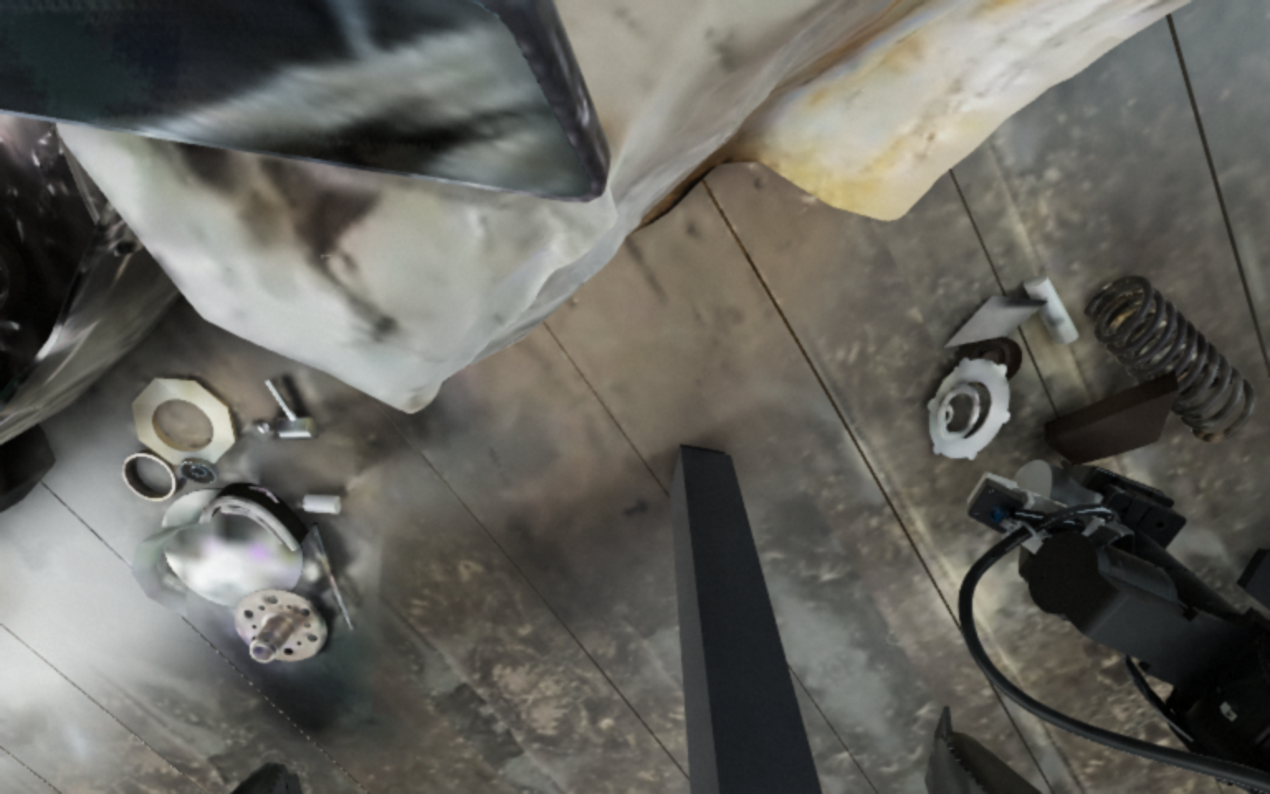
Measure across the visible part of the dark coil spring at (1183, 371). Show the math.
Actual size ≈ 17.4 cm
Endpoints: (1101, 289), (1241, 429)
Size in the image = √((1241 − 1101)² + (429 − 289)²) = 198 px
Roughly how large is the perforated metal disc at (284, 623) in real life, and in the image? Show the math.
Actual size ≈ 10.1 cm
Endpoints: (236, 627), (325, 621)
Size in the image = √((325 − 236)² + (627 − 621)²) = 89 px
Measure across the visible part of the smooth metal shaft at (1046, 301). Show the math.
Actual size ≈ 6.9 cm
Endpoints: (1033, 277), (1068, 342)
Size in the image = √((1068 − 1033)² + (342 − 277)²) = 74 px
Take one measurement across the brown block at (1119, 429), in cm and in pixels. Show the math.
Actual size ≈ 5.4 cm
Endpoints: (1106, 397), (1128, 451)
Size in the image = √((1128 − 1106)² + (451 − 397)²) = 58 px
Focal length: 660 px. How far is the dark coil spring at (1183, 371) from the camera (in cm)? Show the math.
Depth = focal length × actual size / size in the image = 660 × 17.4 / 198 = 58.0 cm
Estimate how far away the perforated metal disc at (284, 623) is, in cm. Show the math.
Depth = focal length × actual size / size in the image = 660 × 10.1 / 89 = 74.9 cm
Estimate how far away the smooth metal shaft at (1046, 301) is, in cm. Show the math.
Depth = focal length × actual size / size in the image = 660 × 6.9 / 74 = 61.5 cm
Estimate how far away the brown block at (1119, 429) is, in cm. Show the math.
Depth = focal length × actual size / size in the image = 660 × 5.4 / 58 = 61.4 cm
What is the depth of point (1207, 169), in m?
0.561
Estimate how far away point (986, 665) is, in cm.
44.4
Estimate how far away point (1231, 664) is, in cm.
39.9
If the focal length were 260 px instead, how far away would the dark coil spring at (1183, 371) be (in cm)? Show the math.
Depth = focal length × actual size / size in the image = 260 × 17.4 / 198 = 22.8 cm
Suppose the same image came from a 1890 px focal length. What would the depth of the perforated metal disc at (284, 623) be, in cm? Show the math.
Depth = focal length × actual size / size in the image = 1890 × 10.1 / 89 = 214.5 cm
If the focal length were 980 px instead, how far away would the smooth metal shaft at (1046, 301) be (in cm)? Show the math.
Depth = focal length × actual size / size in the image = 980 × 6.9 / 74 = 91.4 cm
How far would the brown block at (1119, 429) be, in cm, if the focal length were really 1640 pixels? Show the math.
Depth = focal length × actual size / size in the image = 1640 × 5.4 / 58 = 152.7 cm
